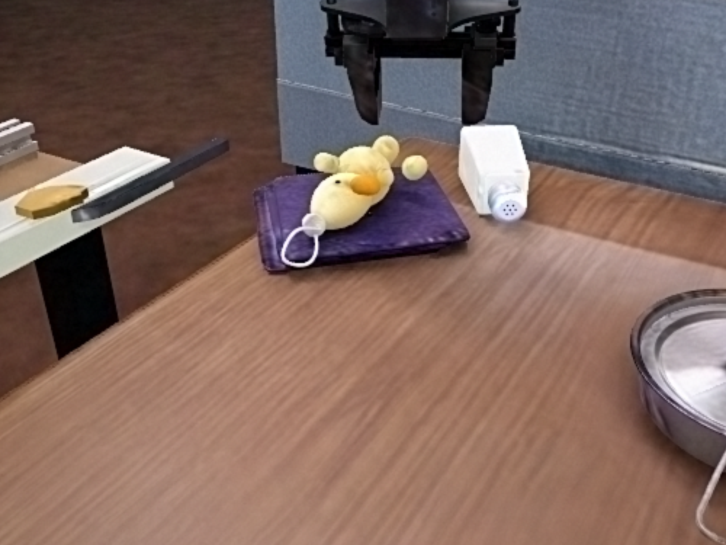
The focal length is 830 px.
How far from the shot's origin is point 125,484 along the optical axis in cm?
31.3

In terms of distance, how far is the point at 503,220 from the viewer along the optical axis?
474 millimetres

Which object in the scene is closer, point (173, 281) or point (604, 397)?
point (604, 397)

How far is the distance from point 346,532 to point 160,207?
1804 millimetres

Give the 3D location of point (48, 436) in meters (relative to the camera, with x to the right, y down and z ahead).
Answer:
(-0.124, 0.065, 0.335)

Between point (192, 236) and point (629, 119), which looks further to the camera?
point (192, 236)

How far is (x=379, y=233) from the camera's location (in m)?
0.451

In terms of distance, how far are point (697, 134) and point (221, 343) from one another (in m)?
0.317

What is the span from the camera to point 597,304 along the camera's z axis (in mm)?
411

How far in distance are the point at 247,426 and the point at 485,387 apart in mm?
102

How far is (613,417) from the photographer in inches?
13.35

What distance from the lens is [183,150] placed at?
2.306 meters

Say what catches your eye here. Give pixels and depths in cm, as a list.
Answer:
- yellow duck [352, 179]: 44.2 cm
- white container [482, 159]: 48.7 cm

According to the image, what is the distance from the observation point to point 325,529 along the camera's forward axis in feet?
0.959

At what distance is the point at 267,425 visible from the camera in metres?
0.339

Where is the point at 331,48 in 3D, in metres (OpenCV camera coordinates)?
(-0.016, -0.117, 0.437)

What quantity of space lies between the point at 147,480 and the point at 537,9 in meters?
0.372

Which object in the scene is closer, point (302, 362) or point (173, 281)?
point (302, 362)
